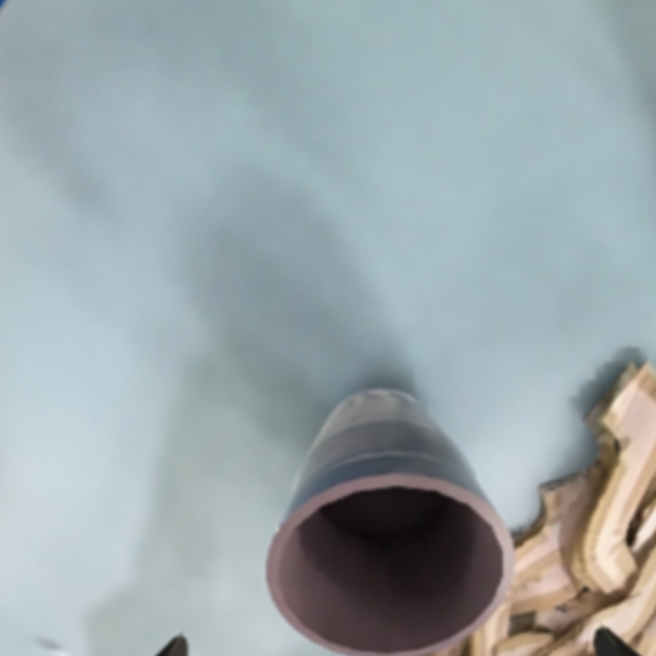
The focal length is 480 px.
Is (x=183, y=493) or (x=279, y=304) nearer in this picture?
(x=279, y=304)

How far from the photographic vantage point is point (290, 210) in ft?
0.624

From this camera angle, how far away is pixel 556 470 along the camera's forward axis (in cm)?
20.5

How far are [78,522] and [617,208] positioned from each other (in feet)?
1.033

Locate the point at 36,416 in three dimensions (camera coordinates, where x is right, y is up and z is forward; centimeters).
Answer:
(-15.3, -4.3, 21.8)

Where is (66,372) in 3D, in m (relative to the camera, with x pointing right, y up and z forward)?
(-0.128, -0.019, 0.211)

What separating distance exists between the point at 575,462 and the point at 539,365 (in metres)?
0.055

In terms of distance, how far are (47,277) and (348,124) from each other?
0.153 m

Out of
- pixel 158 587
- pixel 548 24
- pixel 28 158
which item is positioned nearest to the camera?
pixel 548 24

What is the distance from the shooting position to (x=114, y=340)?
0.206m

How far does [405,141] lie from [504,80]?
51 mm

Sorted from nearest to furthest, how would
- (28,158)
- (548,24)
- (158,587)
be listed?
(548,24), (28,158), (158,587)

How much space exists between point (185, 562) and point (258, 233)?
0.174 m

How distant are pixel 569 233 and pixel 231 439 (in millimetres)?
174

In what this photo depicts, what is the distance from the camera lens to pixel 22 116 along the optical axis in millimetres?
188

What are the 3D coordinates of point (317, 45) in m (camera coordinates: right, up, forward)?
(-0.006, 0.117, 0.176)

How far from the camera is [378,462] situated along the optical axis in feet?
0.383

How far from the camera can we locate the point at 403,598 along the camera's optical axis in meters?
0.144

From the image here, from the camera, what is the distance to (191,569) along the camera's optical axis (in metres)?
0.229

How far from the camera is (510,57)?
170 millimetres

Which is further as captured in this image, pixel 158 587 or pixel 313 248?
pixel 158 587

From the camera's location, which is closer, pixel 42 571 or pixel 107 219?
pixel 107 219

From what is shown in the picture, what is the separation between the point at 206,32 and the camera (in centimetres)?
17.7
